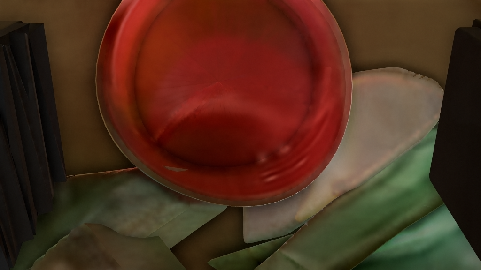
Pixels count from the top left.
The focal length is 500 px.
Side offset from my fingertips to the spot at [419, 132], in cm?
4.1 cm to the right
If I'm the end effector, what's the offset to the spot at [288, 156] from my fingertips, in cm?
1.0 cm to the right, 2.4 cm down, 2.7 cm forward
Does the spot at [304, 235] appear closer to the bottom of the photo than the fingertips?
Yes
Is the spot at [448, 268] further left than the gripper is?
No
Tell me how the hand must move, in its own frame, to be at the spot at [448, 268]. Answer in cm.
4.8 cm to the right, 4.8 cm down, 1.8 cm forward
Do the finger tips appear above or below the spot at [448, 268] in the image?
Above
